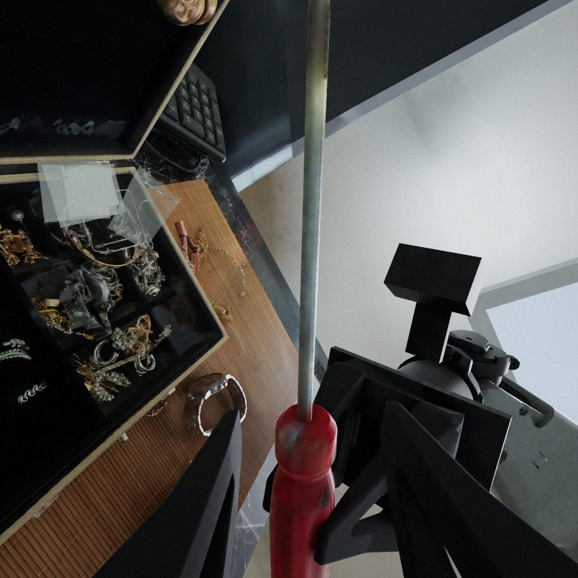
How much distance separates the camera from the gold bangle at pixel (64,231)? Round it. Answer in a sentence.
The camera sees the gold bangle at pixel (64,231) at a depth of 27 cm.
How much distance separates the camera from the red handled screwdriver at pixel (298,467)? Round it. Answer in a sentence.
The camera sees the red handled screwdriver at pixel (298,467) at a depth of 12 cm.
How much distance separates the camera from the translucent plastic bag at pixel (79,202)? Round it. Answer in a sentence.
The camera sees the translucent plastic bag at pixel (79,202) at a depth of 27 cm.
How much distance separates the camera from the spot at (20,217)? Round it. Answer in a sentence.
The camera sees the spot at (20,217) at a depth of 26 cm.
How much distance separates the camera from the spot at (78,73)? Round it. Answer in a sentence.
The camera sees the spot at (78,73) at a depth of 24 cm.
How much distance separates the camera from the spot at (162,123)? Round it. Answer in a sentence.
The camera sees the spot at (162,123) at a depth of 40 cm.
